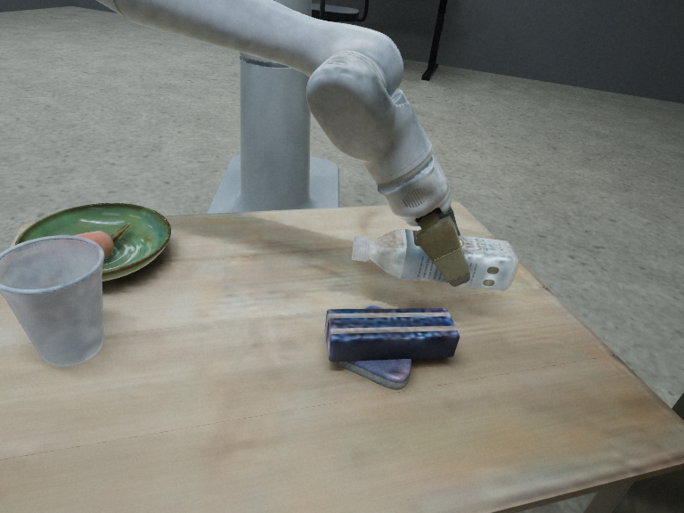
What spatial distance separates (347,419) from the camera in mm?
500

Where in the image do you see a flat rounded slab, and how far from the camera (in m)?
(389,376), 0.534 m

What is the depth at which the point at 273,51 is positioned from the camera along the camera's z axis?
517 mm

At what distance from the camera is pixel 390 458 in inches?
18.34

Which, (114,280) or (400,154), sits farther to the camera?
(114,280)

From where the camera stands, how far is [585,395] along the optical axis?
56.1 centimetres

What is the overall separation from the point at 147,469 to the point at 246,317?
226 mm

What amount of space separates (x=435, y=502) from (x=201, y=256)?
478mm

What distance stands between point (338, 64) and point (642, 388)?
53.0 cm

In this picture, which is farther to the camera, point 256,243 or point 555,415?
point 256,243

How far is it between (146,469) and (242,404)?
10.9cm

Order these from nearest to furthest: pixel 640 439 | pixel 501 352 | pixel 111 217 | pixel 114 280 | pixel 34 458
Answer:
pixel 34 458 < pixel 640 439 < pixel 501 352 < pixel 114 280 < pixel 111 217

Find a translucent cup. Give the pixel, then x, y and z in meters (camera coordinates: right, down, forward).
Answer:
[32, 283], at (-0.343, 0.030, 0.518)

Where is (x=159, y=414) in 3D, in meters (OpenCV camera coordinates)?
(-0.188, 0.163, 0.481)

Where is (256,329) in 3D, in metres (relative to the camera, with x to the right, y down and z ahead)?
(-0.111, 0.093, 0.601)

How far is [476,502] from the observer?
0.436m

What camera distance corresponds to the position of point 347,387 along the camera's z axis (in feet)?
1.756

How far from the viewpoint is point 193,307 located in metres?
0.623

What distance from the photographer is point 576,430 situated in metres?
0.517
